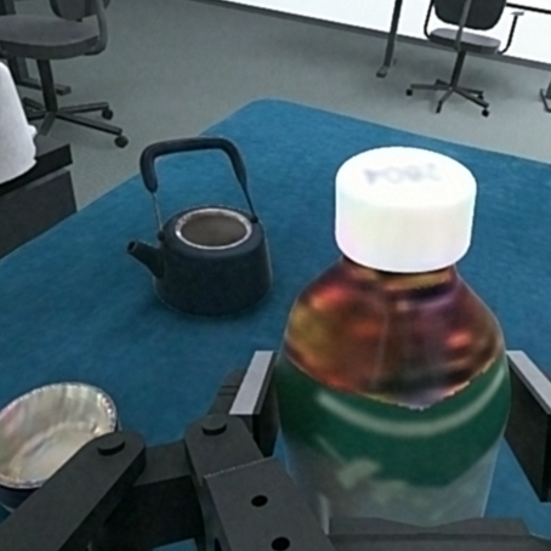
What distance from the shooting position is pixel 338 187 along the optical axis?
9.9 centimetres

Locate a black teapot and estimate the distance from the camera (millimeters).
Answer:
(221, 278), 375 millimeters

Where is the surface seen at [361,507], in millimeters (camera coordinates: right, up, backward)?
(21, -54, -117)

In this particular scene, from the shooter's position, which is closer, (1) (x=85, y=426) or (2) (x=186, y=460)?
(2) (x=186, y=460)

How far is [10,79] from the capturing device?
1.738 ft

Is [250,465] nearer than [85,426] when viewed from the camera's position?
Yes

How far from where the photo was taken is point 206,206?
1.393 feet

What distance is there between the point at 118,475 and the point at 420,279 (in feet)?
0.22

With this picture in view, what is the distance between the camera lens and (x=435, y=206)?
88 mm

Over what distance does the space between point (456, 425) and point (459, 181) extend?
0.05 m

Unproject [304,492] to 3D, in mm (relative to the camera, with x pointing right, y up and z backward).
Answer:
(9, -57, -134)

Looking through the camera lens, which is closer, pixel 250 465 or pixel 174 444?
pixel 250 465

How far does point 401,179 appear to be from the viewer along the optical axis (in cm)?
9.6

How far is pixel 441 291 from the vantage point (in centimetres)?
10.1

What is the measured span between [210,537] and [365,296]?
0.05 m

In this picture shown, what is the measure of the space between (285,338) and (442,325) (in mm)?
41

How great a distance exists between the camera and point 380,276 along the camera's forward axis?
0.10 meters

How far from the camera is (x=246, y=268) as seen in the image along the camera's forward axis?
382 mm
